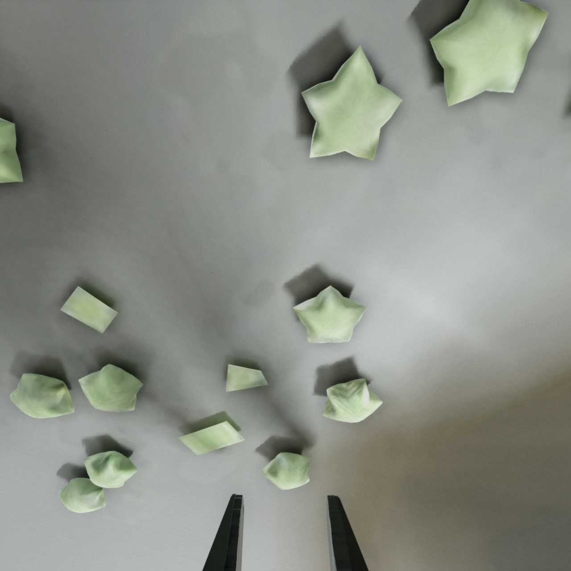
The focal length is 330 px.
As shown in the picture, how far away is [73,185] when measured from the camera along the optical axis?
0.214ft

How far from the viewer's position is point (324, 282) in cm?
7.7

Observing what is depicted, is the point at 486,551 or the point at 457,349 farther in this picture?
the point at 486,551

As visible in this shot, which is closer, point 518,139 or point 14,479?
point 518,139

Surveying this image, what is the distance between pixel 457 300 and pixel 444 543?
12.7 centimetres

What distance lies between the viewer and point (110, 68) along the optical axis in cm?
5.5

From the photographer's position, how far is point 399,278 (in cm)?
7.6

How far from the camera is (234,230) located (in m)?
0.070

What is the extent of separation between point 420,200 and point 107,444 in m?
0.115

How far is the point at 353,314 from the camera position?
7.2 centimetres

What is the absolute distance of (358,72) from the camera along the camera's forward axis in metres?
0.049

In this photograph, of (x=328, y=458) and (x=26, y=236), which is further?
(x=328, y=458)

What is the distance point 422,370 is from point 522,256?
3.7 cm

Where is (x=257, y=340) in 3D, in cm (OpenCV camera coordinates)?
(-0.7, 1.4, 8.5)

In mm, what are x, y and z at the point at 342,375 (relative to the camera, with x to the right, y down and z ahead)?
(16, 25, 92)

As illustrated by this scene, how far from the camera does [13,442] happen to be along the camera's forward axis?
106 millimetres

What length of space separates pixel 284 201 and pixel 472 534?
161 mm
